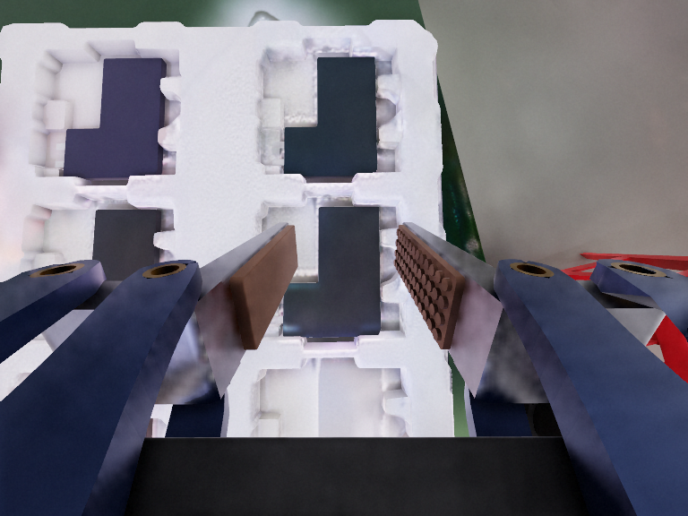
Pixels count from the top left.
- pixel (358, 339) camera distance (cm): 12.7
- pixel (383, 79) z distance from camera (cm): 13.8
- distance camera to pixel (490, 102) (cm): 106.0
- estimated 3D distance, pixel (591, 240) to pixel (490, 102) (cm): 81.5
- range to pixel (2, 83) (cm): 13.5
